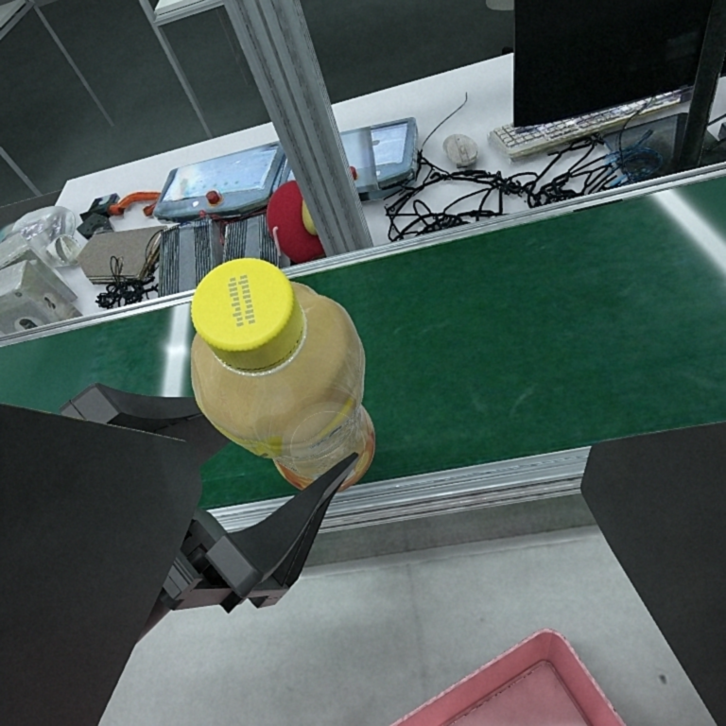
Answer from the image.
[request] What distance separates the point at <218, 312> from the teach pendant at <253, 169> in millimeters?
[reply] 1040 mm
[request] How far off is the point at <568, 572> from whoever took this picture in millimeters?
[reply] 508 mm
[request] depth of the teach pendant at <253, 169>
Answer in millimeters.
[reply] 1092 mm
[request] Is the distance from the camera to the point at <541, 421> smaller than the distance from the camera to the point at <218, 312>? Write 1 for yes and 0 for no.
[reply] 0
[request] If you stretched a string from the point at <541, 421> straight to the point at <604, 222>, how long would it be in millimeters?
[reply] 232 mm
